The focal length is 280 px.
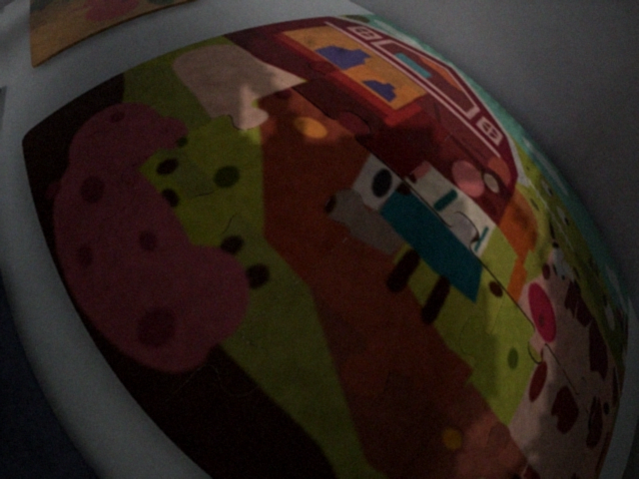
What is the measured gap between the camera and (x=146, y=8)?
0.097m

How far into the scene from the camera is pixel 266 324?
55 mm

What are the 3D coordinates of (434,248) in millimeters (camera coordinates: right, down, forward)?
(33, 3, 75)

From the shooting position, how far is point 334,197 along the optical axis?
7.2 cm

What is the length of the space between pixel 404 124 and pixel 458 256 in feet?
0.178

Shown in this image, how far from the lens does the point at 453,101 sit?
4.73 inches

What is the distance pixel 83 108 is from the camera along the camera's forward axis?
0.063 m

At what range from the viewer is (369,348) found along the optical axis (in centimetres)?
5.8

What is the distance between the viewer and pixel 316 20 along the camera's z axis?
123 mm

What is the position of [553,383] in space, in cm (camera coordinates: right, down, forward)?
(8.9, 5.5, 6.7)

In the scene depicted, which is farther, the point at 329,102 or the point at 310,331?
the point at 329,102

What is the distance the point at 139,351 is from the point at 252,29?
0.449 ft

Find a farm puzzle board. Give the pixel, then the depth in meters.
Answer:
(296, 422), 0.048 meters

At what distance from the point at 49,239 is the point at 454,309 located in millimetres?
110

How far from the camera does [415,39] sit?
0.152m

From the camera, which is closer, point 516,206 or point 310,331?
point 310,331

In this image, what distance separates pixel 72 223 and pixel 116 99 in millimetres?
48
